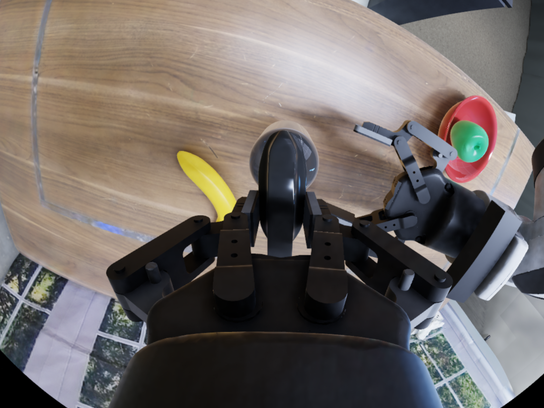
### What up/down adjustment of the end effector, in its own frame, centers it on the green apple?
up: 3.7 cm

### Work out how far left or right the green apple is from the claw.
right: 29.5 cm

### For alignment with the yellow banana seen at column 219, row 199, what lateral step should the arm take?
left: 9.0 cm

### Along the approach axis only, how far from the fingertips to the yellow banana?
~16.2 cm

